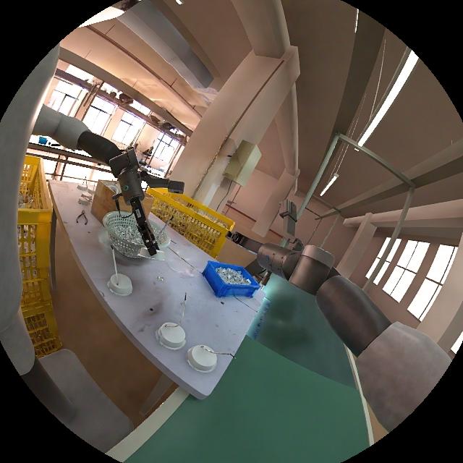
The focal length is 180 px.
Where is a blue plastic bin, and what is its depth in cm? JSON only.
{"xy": [215, 280], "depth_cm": 62.0}
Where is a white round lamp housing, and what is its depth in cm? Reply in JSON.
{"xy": [119, 288], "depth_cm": 36.4}
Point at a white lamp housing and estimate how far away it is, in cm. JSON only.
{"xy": [171, 336], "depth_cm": 32.2}
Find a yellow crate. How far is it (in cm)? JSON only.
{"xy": [51, 315], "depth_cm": 43.5}
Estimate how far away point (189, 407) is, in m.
0.220
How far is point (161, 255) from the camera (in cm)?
40.0
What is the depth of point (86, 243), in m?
0.443
